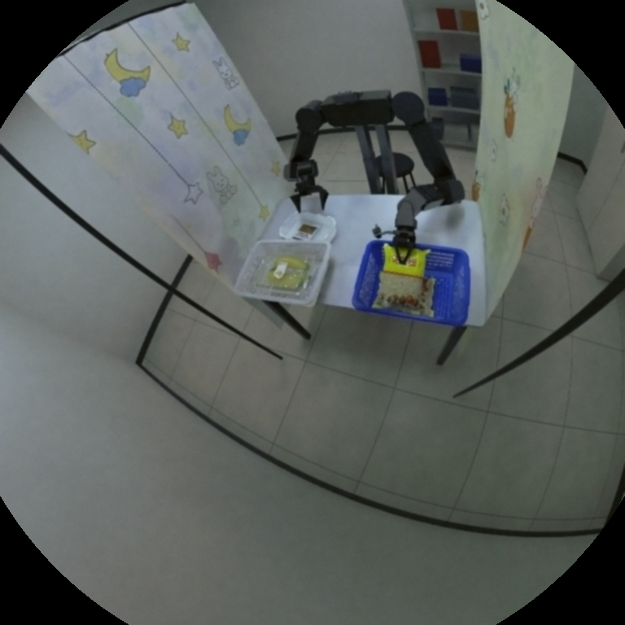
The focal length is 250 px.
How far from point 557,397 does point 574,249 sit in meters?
1.249

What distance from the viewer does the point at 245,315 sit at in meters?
1.976

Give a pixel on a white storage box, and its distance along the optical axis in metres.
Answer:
(326, 225), 1.045 metres

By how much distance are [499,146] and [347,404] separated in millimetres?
1456

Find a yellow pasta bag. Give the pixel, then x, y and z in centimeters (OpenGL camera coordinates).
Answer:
(403, 294), at (27.2, 5.5, -71.3)

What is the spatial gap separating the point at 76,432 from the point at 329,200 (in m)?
1.473

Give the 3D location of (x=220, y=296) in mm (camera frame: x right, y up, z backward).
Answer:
(-844, 145, -2173)

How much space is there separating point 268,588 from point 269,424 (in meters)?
1.224

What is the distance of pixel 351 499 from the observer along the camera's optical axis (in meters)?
1.100

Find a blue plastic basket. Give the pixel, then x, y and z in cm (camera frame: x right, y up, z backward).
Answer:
(376,253), at (22.5, 20.8, -84.3)

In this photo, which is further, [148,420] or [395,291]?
[148,420]

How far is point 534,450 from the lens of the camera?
2.898 ft

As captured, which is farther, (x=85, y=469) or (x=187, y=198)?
(x=187, y=198)

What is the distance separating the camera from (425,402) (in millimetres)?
1274

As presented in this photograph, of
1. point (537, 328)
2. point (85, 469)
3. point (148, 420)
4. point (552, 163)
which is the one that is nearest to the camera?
point (552, 163)

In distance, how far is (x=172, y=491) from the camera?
58.8 cm

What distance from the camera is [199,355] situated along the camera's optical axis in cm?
197.6

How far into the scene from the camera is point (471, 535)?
0.736 m

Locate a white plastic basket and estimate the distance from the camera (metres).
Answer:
[319,280], 0.822 metres

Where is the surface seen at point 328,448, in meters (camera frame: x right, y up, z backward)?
(0.095, -0.818, -1.345)

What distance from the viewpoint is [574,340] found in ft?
3.278
